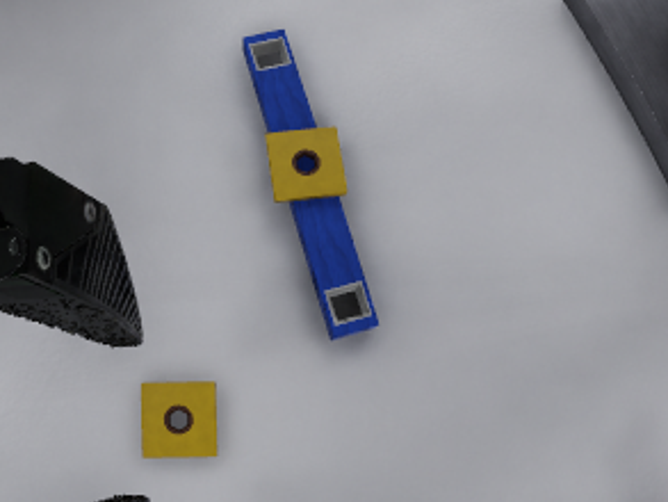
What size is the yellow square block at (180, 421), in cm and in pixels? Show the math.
Actual size ≈ 2.9 cm
Endpoints: (180, 381), (180, 458)
Apparent size = 458 - 381 = 77 px
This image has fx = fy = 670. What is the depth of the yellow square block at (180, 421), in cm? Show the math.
Depth = focal length × actual size / apparent size = 670 × 2.9 / 77 = 25.2 cm
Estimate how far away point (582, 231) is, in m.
0.28
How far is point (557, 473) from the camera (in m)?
0.26
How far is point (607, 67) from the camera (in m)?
0.29
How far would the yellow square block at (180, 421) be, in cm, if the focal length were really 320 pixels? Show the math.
Depth = focal length × actual size / apparent size = 320 × 2.9 / 77 = 12.1 cm
